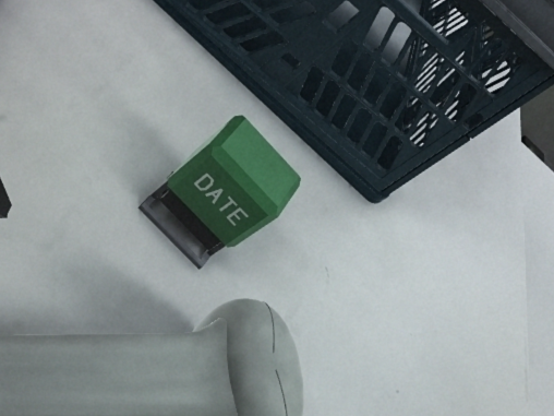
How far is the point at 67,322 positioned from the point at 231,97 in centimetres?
18.4

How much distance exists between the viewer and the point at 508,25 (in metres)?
0.378

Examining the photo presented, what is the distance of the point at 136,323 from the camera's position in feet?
1.086

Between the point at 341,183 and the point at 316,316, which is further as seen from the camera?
the point at 341,183

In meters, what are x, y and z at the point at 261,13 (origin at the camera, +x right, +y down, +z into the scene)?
(-0.009, -0.109, 0.425)

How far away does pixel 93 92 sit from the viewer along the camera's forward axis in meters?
0.375

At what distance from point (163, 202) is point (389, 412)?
17.1 centimetres

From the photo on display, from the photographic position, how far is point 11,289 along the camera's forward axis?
0.985ft

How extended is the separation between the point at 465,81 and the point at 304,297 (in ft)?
0.480

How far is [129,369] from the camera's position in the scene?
0.251 meters

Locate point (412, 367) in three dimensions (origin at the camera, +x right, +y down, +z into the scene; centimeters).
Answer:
(7.9, 9.3, 44.1)

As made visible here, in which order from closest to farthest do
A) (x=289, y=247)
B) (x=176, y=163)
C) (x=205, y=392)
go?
(x=205, y=392) < (x=176, y=163) < (x=289, y=247)

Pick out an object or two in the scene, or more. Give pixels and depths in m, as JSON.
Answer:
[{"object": "date stamp", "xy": [232, 182], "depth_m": 0.326}, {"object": "dark teal crate", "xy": [305, 75], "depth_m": 0.443}]

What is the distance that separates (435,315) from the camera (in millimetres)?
479

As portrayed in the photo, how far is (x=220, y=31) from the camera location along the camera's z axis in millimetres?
441

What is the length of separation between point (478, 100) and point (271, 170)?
0.474ft

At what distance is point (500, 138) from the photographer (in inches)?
25.89

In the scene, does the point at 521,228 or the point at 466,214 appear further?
the point at 521,228
